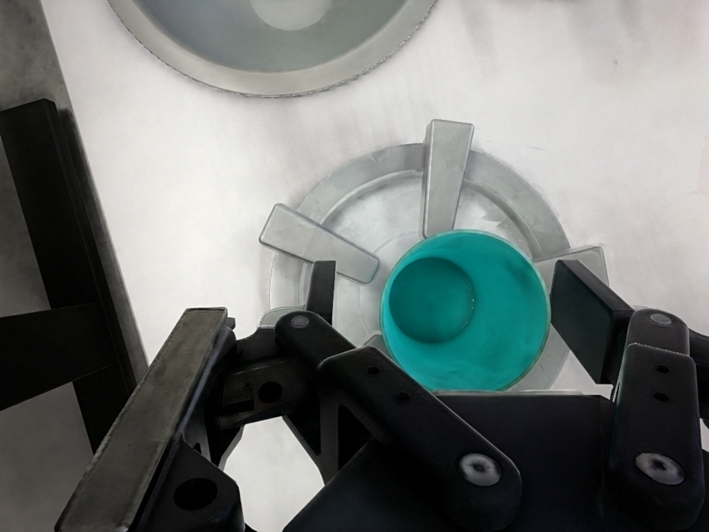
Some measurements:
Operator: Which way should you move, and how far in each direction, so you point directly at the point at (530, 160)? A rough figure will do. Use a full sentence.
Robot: For a straight-on approach to the point at (530, 160), shift the end effector 5 centimeters to the right and 2 centimeters up.
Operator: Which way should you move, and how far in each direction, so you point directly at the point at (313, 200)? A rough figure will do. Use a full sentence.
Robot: For a straight-on approach to the point at (313, 200), shift the end effector 4 centimeters to the left and 1 centimeter up.
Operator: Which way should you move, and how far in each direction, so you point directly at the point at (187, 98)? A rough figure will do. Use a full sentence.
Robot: For a straight-on approach to the point at (187, 98), shift the end effector 10 centimeters to the left and 5 centimeters up.
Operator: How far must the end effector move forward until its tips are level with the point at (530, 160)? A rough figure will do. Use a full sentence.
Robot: The forward distance from the fingertips along the approach axis to the point at (530, 160) is 7 centimeters.
